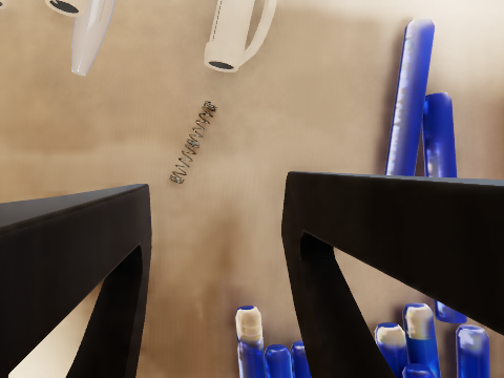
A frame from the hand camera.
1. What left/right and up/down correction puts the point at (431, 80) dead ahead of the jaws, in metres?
0.058 metres to the right, 0.020 metres up
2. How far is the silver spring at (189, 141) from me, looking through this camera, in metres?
0.108 metres
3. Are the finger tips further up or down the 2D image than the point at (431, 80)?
down
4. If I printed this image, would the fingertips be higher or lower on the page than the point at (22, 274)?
higher
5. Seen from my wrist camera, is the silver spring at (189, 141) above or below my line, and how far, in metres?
0.005 metres up
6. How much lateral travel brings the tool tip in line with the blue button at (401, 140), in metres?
0.047 metres to the right
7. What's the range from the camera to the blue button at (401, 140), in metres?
0.099 metres
